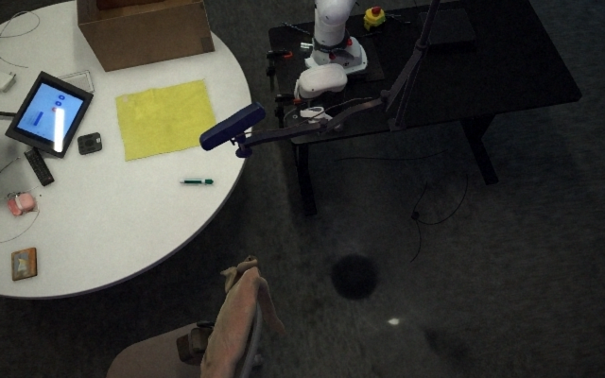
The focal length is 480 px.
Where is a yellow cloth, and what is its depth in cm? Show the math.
Location: (151, 133)
Endpoints: (120, 128), (212, 110)
Apparent span = √((212 − 120)² + (128 − 110)²) = 94 px
Physical span ≈ 36.2 cm
Distance from the camera = focal length × physical span ÷ apparent span = 480 × 36.2 ÷ 94 = 184.9 cm
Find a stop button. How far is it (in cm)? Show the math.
Location: (377, 16)
Endpoints: (374, 7), (374, 31)
Apparent span = 31 − 7 = 24 px
Physical span ≈ 9.8 cm
Distance from the camera = focal length × physical span ÷ apparent span = 480 × 9.8 ÷ 24 = 196.0 cm
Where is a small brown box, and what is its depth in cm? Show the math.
Location: (26, 256)
Endpoints: (23, 249), (24, 278)
Apparent span = √((24 − 23)² + (278 − 249)²) = 29 px
Physical span ≈ 10.2 cm
Distance from the camera = focal length × physical span ÷ apparent span = 480 × 10.2 ÷ 29 = 168.8 cm
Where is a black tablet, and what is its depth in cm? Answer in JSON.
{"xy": [45, 115], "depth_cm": 179.7}
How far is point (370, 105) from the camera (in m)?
1.31
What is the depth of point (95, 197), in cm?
171.6
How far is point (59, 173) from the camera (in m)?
1.76
